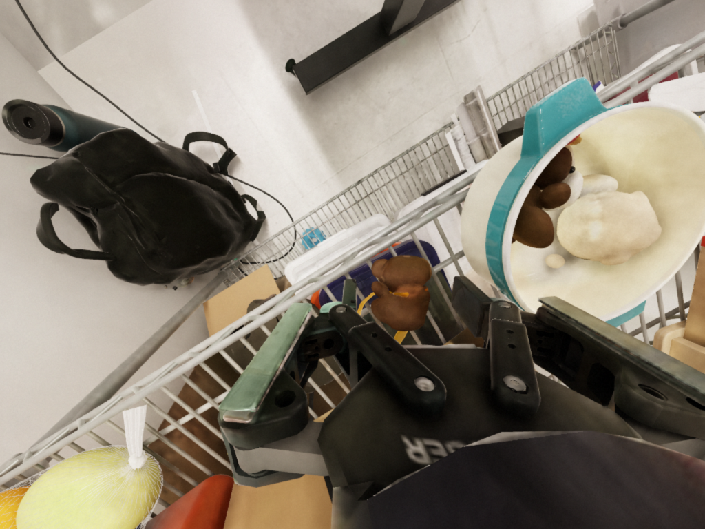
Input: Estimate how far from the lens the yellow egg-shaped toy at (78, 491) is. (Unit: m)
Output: about 0.179 m
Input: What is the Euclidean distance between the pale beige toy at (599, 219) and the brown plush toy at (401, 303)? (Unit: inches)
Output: about 5.6 in
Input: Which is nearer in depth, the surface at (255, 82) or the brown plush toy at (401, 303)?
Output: the brown plush toy at (401, 303)
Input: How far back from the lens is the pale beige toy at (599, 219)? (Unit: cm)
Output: about 16.7 cm
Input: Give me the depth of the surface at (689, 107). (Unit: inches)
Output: about 7.1 in
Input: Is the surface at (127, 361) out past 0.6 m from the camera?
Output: no
